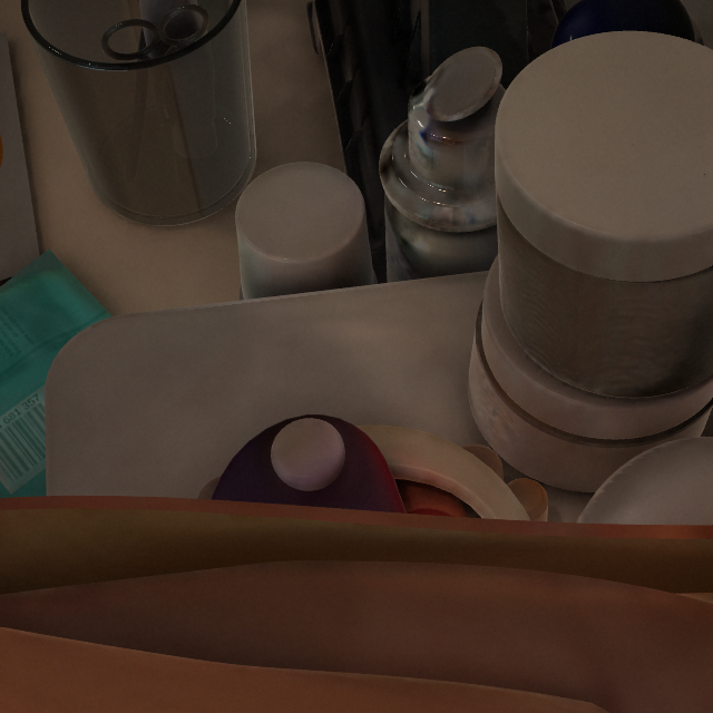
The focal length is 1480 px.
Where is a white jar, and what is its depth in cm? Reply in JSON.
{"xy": [614, 325], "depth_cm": 32.5}
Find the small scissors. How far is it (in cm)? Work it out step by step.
Pixel: (158, 31)
Endpoints: (102, 49), (209, 20)
Size in the image = √((209 - 102)² + (49 - 20)²) = 111 px
Physical size ≈ 3.6 cm
Distance from the camera = focal length × physical size / size in the image = 1480 × 3.6 / 111 = 48.0 cm
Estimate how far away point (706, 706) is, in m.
0.153
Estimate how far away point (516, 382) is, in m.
0.360
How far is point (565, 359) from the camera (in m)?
0.343
